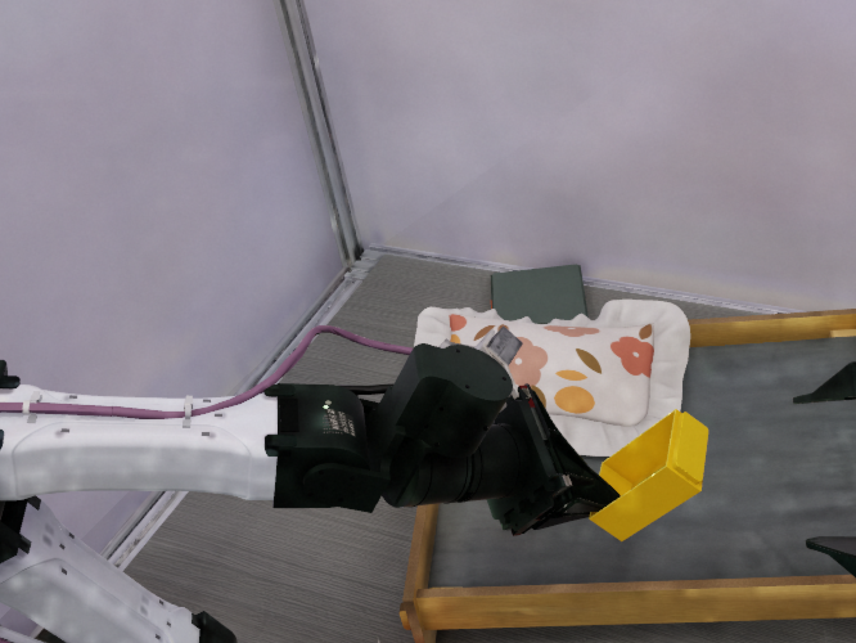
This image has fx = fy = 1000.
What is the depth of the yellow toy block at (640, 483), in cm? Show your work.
Actual size: about 11.5 cm
Endpoints: (591, 520), (707, 435)
Size in the image = sqrt((707 - 591)^2 + (520 - 435)^2) = 144 px
Depth = focal length * actual size / size in the image = 1000 * 11.5 / 144 = 79.9 cm
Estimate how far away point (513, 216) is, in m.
1.420
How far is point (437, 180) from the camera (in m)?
1.432
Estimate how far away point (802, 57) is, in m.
1.112
